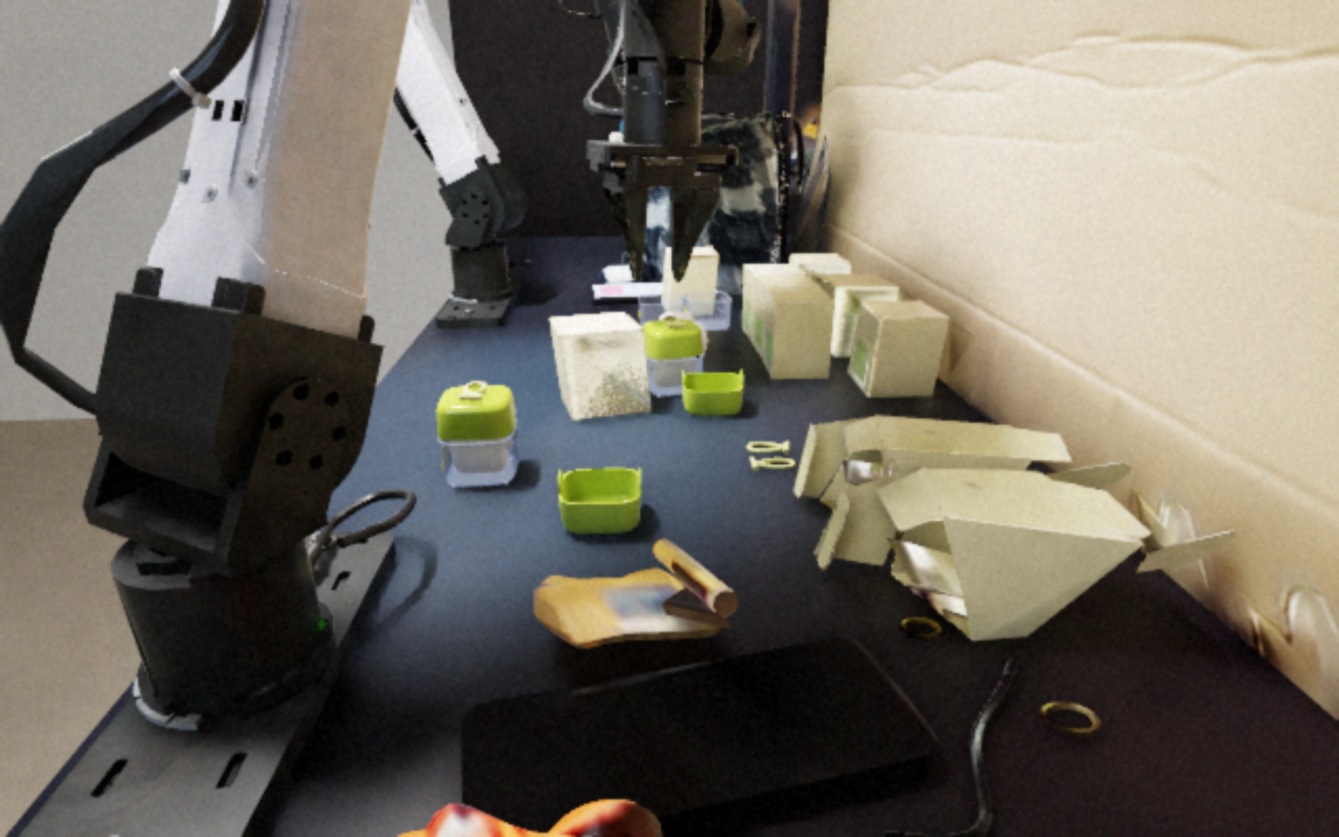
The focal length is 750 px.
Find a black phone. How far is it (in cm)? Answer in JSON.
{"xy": [804, 745], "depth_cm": 26.5}
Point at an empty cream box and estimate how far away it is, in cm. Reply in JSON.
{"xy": [1007, 536], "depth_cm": 32.0}
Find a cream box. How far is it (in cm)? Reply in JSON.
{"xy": [770, 270], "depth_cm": 73.0}
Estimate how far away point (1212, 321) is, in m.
0.34
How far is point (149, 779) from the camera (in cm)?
25.2
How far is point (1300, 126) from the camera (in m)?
0.29
